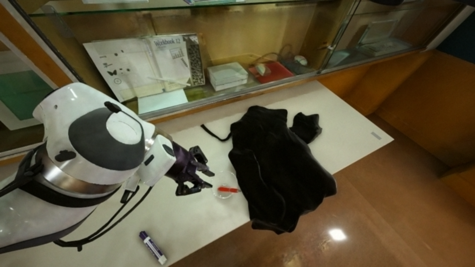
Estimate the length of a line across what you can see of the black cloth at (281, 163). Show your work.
True size ≈ 57.2 cm
Opposite edges: (252, 106), (307, 213)
Apparent size = √((307 − 252)² + (213 − 106)²) = 120 px
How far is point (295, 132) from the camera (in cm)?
77.5
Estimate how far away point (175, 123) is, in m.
0.781
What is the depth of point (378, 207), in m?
1.318
